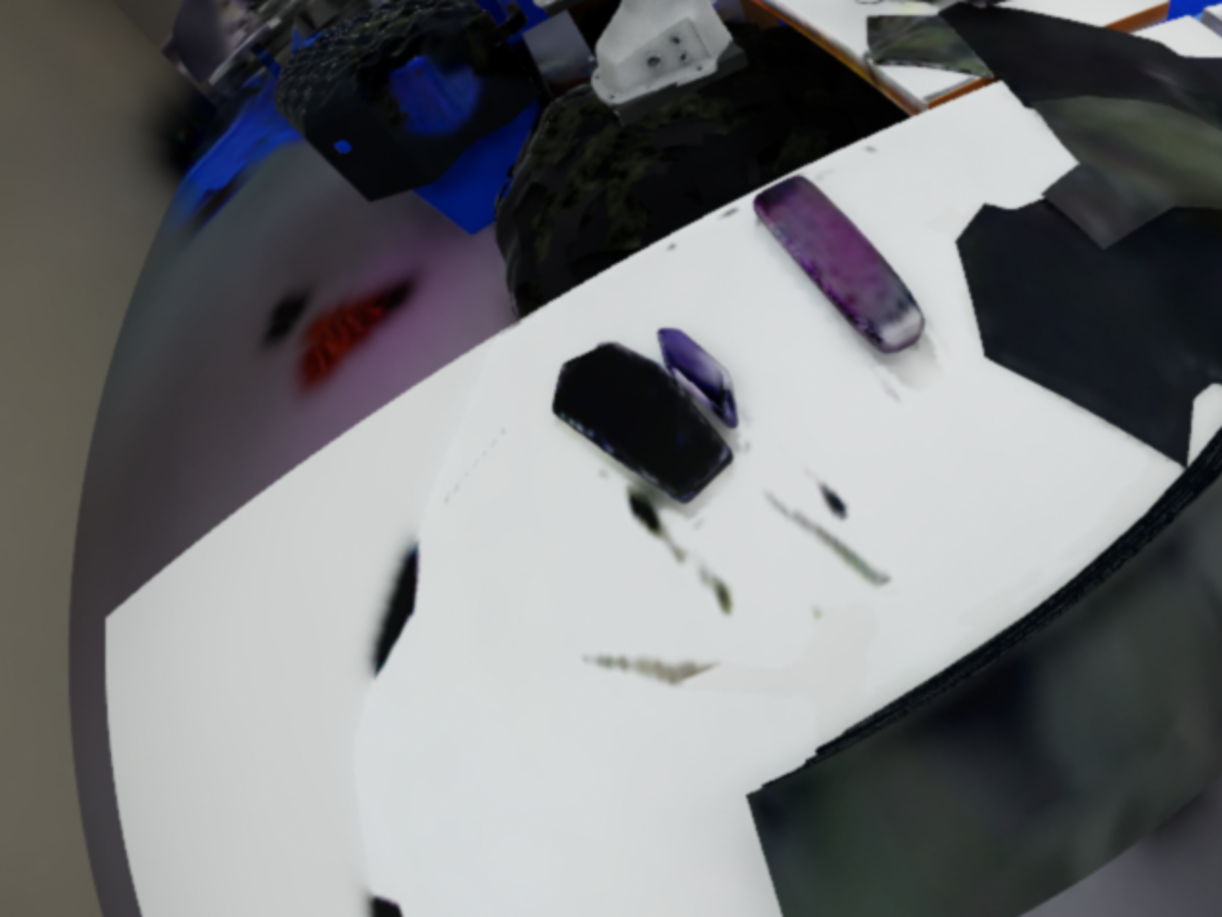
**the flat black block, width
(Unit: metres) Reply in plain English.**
It measures about 0.090m.

